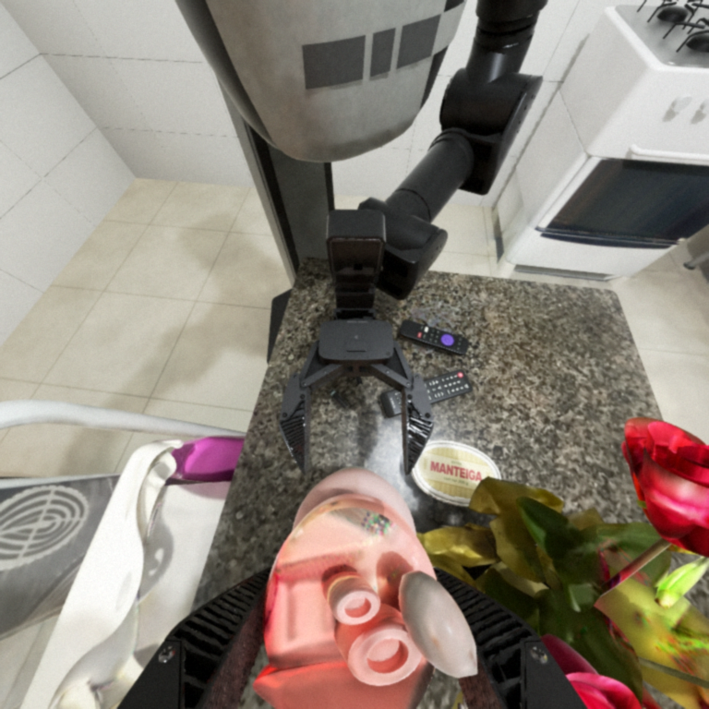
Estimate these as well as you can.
Tell me if the long black remote @ (438, 390) is farther away than point (210, 690). Reply YES or NO.
Answer:
YES
Which one is closer to the lens, point (413, 283) or point (378, 68), in this image? Answer in a sentence.
Answer:
That's point (378, 68).
distance camera point (595, 542)
Roughly is fine. Tell me briefly.
Answer:
Roughly 19 centimeters.
I need the actual distance from point (378, 68) to the long black remote @ (438, 390), not the on-screen one. Roughly is fine. Tell me briefly.
Answer:
Roughly 40 centimeters in a straight line.
What's the camera's distance to point (553, 387)? Roughly is fine. Tell me briefly.
Answer:
Approximately 45 centimeters.
